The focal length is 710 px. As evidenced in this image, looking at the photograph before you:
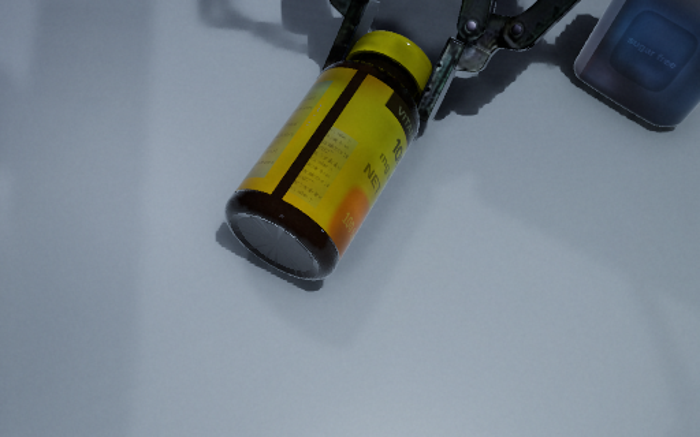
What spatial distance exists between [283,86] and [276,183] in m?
0.097

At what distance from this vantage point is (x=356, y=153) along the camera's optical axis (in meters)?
0.275

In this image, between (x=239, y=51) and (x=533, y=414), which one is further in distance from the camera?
(x=239, y=51)

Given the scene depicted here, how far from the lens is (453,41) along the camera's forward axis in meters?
0.300

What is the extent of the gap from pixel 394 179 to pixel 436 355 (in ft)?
0.276

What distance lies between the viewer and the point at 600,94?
0.361 meters

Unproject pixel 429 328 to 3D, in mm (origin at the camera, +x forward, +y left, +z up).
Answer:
(296, -33, -46)

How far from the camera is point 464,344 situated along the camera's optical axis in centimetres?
29.4

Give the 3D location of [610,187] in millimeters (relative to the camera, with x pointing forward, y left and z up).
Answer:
(336, -123, 15)

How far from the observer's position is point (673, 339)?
0.304m

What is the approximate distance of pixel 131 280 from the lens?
0.964ft

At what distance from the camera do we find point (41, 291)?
0.946ft

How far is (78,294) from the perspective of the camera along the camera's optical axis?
28.9 cm

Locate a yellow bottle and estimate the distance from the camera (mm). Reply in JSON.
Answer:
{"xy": [327, 180], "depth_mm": 267}

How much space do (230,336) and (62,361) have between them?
6.5cm

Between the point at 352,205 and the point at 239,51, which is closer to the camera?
the point at 352,205

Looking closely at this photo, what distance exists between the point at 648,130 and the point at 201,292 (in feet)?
0.757

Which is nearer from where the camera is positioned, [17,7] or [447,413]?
[447,413]
